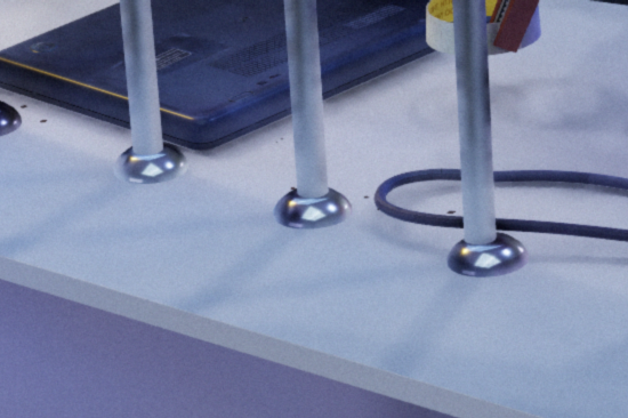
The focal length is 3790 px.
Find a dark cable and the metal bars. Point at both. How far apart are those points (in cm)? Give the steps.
Dark cable: at (523, 174), depth ≈ 259.1 cm
Metal bars: at (498, 247), depth ≈ 246.7 cm
Difference in the image plane ≈ 5.5 cm
Depth difference = 259.1 - 246.7 = 12.4 cm
Straight-line distance = √(difference in the image plane² + depth difference²) = √(5.5² + 12.4²) = 13.6 cm
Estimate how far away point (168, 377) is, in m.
2.54
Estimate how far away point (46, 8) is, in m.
2.94
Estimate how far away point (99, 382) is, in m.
2.59
